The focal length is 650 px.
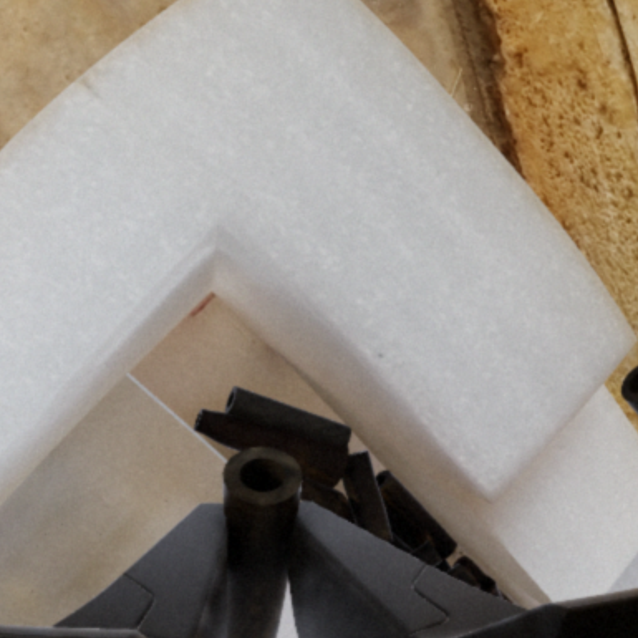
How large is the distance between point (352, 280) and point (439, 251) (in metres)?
0.021

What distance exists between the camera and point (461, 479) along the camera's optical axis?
6.01 inches

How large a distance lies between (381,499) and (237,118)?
0.180 meters

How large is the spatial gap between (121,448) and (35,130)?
14.0 centimetres

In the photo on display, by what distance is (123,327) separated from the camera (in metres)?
0.131

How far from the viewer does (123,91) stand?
0.119m

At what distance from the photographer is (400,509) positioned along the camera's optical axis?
26.5 centimetres

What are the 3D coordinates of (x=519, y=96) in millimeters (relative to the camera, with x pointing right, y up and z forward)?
(220, 241, 661)

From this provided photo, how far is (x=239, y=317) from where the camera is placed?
252 millimetres

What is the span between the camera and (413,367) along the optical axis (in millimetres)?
139

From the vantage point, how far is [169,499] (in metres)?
0.230

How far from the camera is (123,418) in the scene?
0.225m

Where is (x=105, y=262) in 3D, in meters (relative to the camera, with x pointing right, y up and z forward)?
(-0.040, 0.011, 0.119)

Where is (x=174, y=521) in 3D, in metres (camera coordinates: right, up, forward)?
(-0.053, -0.075, 0.230)

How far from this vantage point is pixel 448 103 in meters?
0.139
